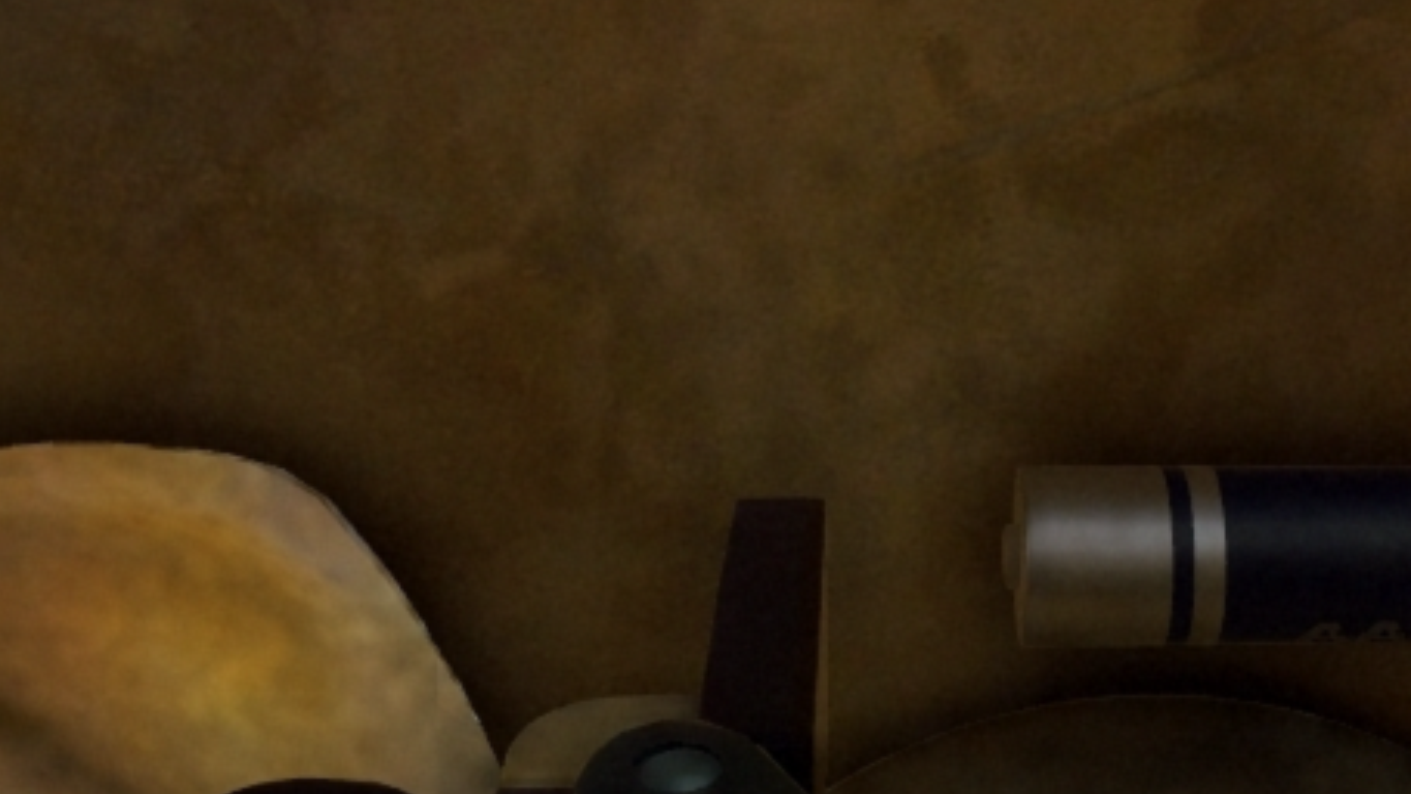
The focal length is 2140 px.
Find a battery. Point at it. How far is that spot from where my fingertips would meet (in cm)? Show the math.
Where the fingertips would meet: at (1234, 579), depth ≈ 17.2 cm
Battery: at (1077, 581), depth ≈ 16.2 cm
Ahead = object depth − fingertip depth = 16.2 − 17.2 = -1.0 cm
Right of the fingertips ≈ -1.3 cm
Down from the fingertips ≈ -0.1 cm
Total distance = √(ahead² + right² + down²) = √((-1.0)² + (-1.3)² + (-0.1)²) = 1.6 cm
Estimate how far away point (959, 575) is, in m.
0.18
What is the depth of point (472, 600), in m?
0.18
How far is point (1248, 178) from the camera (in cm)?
16.8
